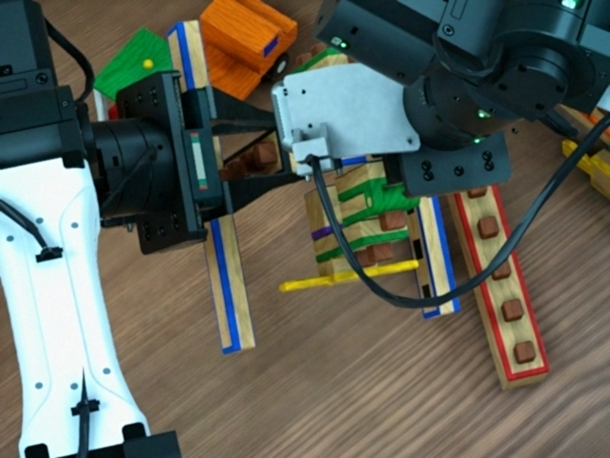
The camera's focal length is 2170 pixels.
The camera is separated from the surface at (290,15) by 6 ft.
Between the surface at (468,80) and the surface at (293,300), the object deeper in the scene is the surface at (293,300).
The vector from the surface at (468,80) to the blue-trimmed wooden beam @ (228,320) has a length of 1 ft.
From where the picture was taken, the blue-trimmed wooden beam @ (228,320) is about 5 ft away.
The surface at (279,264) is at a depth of 5 ft.
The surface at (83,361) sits 3 ft from the camera.
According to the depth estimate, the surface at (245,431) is 5 ft from the camera.
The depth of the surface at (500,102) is 4 ft.
